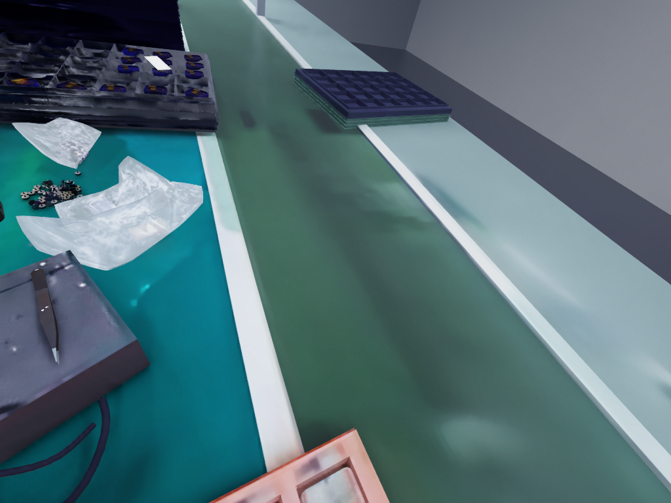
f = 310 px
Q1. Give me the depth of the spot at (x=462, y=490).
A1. 31.0 cm

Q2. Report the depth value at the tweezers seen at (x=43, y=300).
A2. 29.3 cm

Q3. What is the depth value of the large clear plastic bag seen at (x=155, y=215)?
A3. 44.2 cm

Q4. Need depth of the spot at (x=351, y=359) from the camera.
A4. 38.4 cm

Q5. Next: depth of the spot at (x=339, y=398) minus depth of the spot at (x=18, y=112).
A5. -19.4 cm

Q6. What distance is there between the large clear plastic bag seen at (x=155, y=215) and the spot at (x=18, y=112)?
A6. 37.0 cm

